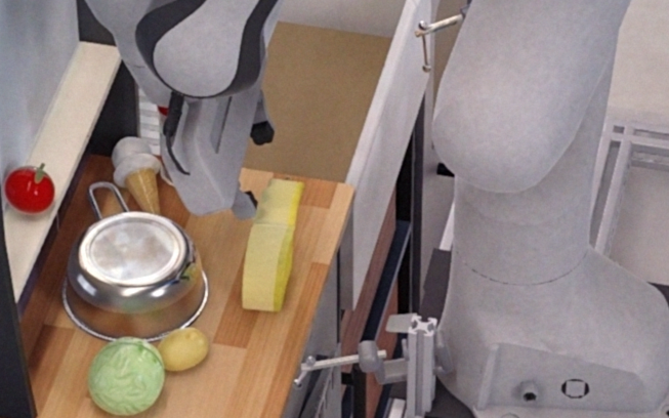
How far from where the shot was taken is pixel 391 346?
3.510 m

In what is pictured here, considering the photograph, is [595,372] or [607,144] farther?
[607,144]

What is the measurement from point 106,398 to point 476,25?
0.492 meters

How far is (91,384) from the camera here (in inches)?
108.07

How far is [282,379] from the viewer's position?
9.184 ft

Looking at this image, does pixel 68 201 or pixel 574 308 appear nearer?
pixel 574 308

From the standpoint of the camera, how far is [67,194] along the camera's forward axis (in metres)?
2.941

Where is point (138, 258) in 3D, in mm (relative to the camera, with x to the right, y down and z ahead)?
(-167, 42, 2833)

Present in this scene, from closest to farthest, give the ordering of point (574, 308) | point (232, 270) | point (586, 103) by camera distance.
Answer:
point (586, 103)
point (574, 308)
point (232, 270)

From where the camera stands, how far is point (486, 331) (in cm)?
268.0

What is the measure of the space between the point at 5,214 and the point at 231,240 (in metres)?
0.249

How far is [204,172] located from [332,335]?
0.449m

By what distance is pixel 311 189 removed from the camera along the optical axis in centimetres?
297.0

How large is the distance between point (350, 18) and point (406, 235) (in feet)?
0.889

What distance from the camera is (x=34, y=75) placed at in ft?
9.146

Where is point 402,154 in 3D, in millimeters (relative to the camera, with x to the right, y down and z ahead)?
(65, -53, 3217)

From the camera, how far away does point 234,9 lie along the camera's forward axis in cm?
248.9

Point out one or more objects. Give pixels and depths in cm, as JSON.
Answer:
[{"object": "yellow sponge", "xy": [278, 237], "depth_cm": 279.6}, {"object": "yellow lemon", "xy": [176, 352], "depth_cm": 278.3}, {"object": "silver pot", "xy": [107, 277], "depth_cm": 281.5}, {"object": "red tomato", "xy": [34, 191], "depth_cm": 272.4}, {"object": "green cabbage", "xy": [134, 380], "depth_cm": 272.8}]
